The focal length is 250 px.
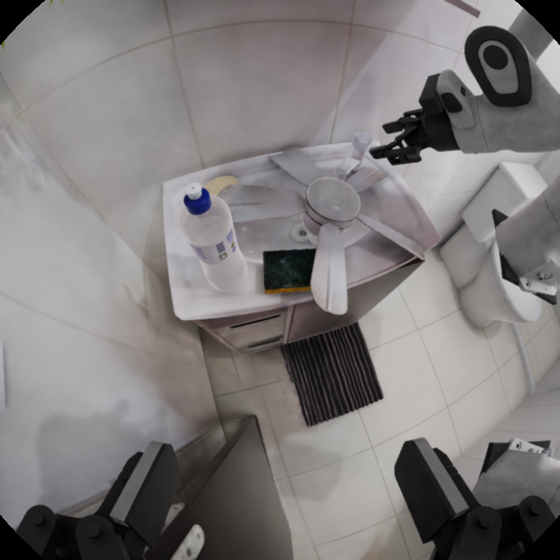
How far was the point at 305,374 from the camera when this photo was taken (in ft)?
3.558

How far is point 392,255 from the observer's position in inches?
16.16

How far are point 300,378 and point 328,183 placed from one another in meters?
0.921

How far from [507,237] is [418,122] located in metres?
0.274

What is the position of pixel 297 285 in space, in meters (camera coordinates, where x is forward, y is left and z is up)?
(0.361, -0.026, -0.008)

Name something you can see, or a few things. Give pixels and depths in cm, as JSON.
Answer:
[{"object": "bottle", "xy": [230, 269], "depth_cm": 32.9}, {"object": "ceiling fan", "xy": [328, 200], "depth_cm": 36.4}]

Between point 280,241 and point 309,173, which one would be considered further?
point 280,241

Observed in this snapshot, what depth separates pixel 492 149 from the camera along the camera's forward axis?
22.5 centimetres

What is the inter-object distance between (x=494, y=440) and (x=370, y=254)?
1.405 meters

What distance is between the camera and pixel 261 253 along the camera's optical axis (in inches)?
18.75

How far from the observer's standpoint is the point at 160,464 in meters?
0.061

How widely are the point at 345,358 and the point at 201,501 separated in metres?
0.974

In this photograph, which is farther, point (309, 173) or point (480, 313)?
point (480, 313)

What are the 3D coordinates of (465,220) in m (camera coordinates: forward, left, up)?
(0.980, -0.912, 0.292)

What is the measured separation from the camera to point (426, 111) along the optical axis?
0.245 m

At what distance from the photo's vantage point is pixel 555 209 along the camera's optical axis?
0.714 ft

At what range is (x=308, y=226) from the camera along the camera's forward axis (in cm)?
41.6

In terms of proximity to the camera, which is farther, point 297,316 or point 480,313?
point 480,313
